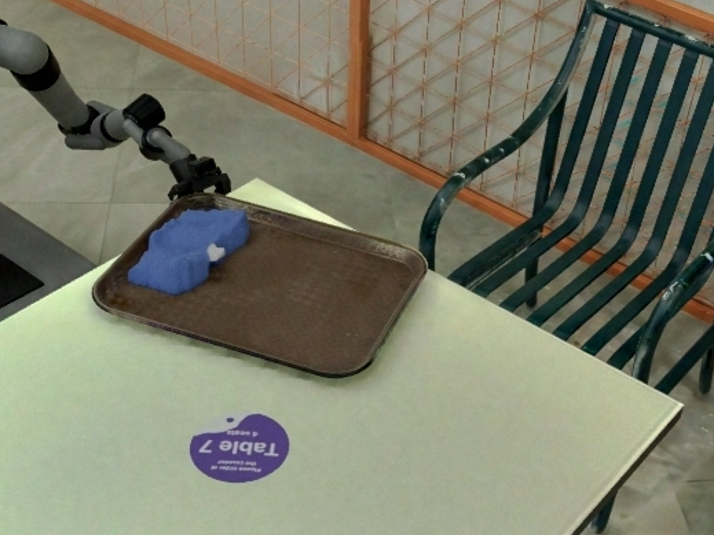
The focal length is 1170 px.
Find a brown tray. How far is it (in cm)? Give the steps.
Position in the image: (336, 315)
Endpoints: (133, 242), (397, 320)
Apparent span = sqrt((397 - 133)**2 + (320 - 242)**2) = 275 px
True span ~ 41.3 cm
Depth = focal length * true span / apparent span = 1170 * 41.3 / 275 = 175.7 cm
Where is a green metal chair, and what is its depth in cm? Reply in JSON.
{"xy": [689, 275], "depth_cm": 208.1}
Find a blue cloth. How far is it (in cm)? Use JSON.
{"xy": [178, 266], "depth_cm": 167.1}
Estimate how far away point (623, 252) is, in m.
2.477
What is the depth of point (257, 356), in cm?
156.5
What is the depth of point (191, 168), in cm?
220.7
